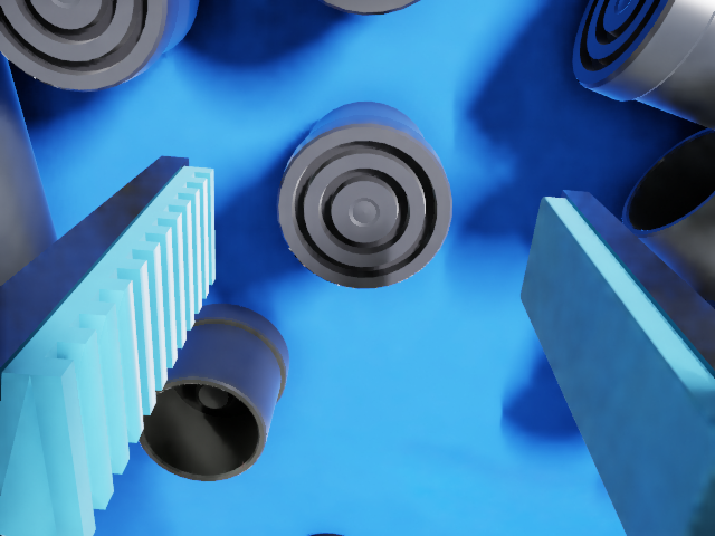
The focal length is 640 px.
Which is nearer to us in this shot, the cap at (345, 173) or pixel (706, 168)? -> the cap at (345, 173)
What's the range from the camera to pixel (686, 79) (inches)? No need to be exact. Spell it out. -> four inches
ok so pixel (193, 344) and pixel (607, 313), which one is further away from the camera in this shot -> pixel (193, 344)
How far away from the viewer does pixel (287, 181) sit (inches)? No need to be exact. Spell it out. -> five inches
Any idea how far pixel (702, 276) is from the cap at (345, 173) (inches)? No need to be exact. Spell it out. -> three inches
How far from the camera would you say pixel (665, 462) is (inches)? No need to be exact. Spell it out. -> two inches
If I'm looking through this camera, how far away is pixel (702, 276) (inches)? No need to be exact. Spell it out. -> five inches
